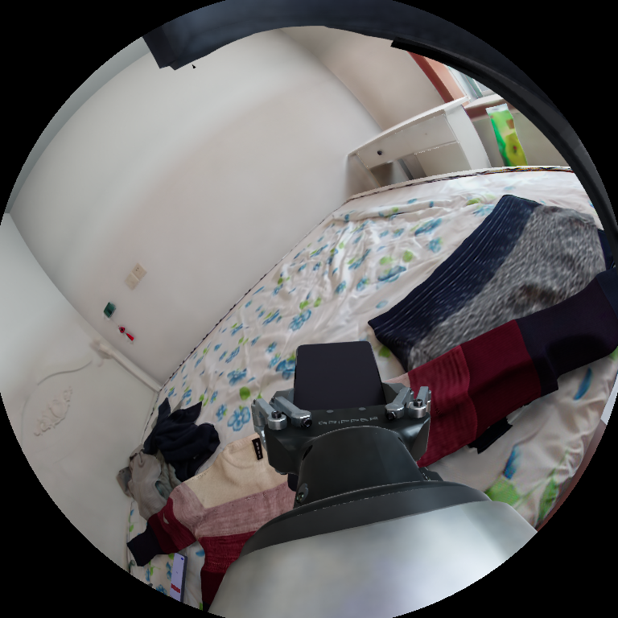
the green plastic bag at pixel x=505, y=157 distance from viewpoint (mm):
726
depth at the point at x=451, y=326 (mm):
320
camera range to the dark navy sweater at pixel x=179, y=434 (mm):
569
